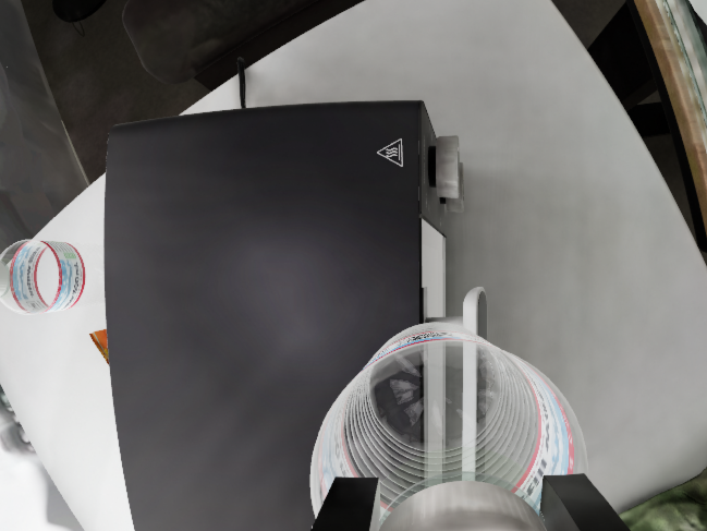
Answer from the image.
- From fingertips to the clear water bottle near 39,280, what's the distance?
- 395 millimeters.
